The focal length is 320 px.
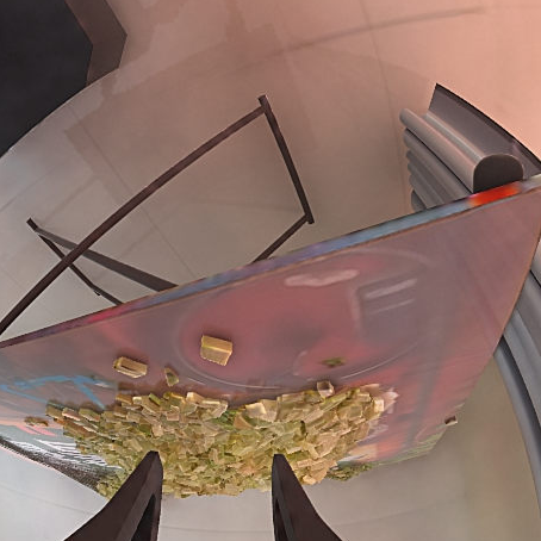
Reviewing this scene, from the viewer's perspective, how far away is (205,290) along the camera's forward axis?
0.146 meters

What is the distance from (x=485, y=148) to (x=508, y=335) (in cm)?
39.2

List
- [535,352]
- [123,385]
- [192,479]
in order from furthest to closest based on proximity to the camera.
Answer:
1. [535,352]
2. [192,479]
3. [123,385]

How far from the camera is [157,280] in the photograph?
17.80 inches

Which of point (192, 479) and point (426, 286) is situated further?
point (192, 479)

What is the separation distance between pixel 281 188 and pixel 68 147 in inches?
26.01

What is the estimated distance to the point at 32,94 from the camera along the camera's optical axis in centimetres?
44.1

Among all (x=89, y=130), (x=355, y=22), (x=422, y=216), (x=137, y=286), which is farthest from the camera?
(x=137, y=286)

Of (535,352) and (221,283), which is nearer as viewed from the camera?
(221,283)

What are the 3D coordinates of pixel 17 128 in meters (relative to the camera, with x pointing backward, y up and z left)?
(-0.480, 0.304, 0.522)

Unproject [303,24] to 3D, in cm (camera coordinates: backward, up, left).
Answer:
(-61.6, 58.6, -9.5)

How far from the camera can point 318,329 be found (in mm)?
175

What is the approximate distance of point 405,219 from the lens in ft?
0.426

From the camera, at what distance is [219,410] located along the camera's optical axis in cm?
23.7

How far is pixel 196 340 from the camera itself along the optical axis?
17.6 centimetres

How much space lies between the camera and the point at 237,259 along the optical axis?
1151 millimetres

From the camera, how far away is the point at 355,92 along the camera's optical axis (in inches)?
29.53

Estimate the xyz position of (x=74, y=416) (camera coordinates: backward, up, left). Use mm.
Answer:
(-264, -152, 198)

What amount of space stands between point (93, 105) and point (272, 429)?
87.0cm

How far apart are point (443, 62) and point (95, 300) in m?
1.554

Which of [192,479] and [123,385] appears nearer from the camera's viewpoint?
[123,385]

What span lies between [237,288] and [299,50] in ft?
2.490

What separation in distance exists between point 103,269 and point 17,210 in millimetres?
414
